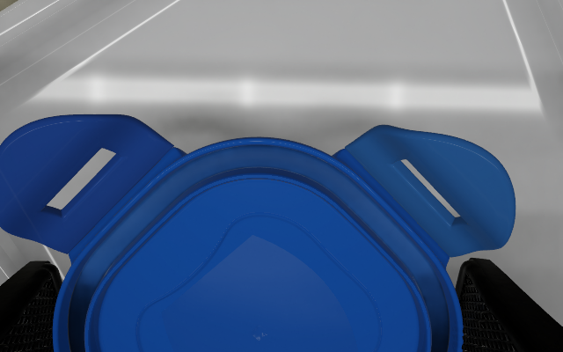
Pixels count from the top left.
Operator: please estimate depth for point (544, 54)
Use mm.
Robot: around 150mm
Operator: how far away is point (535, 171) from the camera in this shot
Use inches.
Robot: around 6.2in
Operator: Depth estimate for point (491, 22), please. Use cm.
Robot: around 15.0cm
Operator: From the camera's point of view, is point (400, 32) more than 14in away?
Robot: no
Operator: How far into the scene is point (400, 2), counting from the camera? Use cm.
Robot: around 14.8cm
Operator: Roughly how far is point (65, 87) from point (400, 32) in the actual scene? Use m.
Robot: around 0.101m
